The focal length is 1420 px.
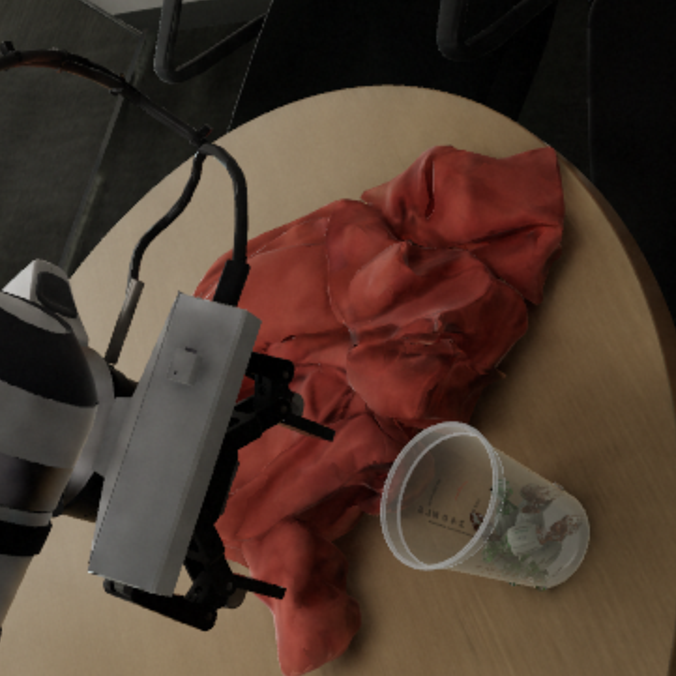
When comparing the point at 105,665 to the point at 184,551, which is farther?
the point at 105,665

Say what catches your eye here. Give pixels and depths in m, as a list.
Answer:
- clear cup [551, 540]: 0.873 m

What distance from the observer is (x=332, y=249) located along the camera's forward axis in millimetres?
1075

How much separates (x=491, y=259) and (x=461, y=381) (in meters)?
0.093

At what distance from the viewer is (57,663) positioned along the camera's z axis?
1.275 m

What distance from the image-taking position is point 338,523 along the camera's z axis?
1033mm

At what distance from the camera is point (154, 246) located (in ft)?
4.582

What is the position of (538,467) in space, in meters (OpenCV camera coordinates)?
(0.136, 0.088, 0.958)

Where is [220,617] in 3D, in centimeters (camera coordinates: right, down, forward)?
(-9.4, 22.3, 114.0)

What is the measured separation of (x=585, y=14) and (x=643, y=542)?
1.445m

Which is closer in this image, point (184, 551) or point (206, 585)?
point (184, 551)

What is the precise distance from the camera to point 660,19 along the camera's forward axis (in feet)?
4.428

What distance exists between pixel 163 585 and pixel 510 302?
425 mm

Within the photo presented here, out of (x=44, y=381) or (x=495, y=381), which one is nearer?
(x=44, y=381)

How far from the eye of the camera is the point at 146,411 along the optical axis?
650 millimetres

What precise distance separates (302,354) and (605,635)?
318 mm

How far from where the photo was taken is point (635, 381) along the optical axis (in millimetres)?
924

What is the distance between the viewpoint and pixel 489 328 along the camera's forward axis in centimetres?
98.3
